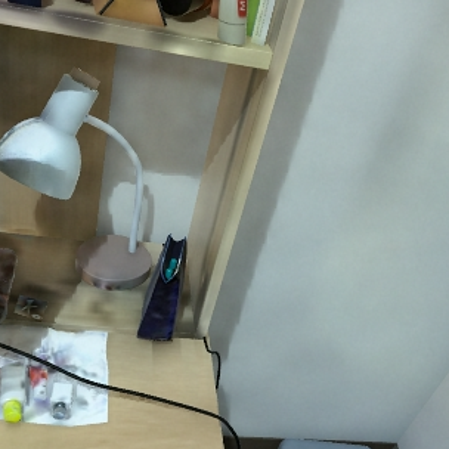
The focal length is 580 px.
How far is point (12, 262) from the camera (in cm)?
99.3
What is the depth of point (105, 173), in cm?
104.0
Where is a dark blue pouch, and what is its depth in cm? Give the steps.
Position in the image: (158, 290)
Opposite edges: (154, 339), (174, 240)
Span in pixels = sqrt((174 - 154)^2 + (339 - 240)^2) = 101 px
Physical span ≈ 16.8 cm
Distance = focal length * physical span / span in pixels = 580 * 16.8 / 101 = 96.5 cm
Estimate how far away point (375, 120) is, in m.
1.018
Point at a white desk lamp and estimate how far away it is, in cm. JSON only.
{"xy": [40, 139], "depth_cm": 76.1}
